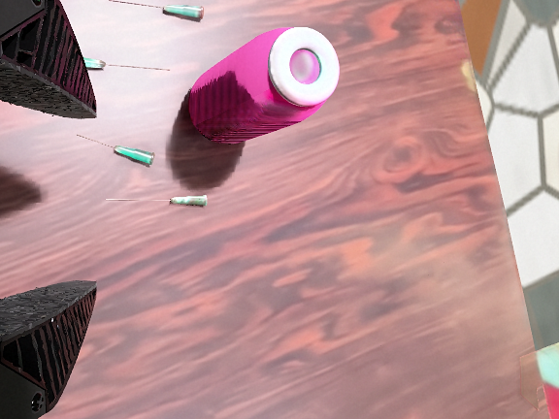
Input: Looking at the picture, what's the actual width of the pink thread spool in centimetres? Roughly is fine. Answer in JSON.
Output: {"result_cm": 4}
Input: Could you work out the distance between the green needle at column 138, row 152 and the pink thread spool at column 252, row 102 in centimetres? Roughly is fine. Answer in JSON.
Output: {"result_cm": 9}
Input: Which is further into the scene, the pink thread spool or the green needle at column 138, row 152? Answer in JSON.
Output: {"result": "green needle"}
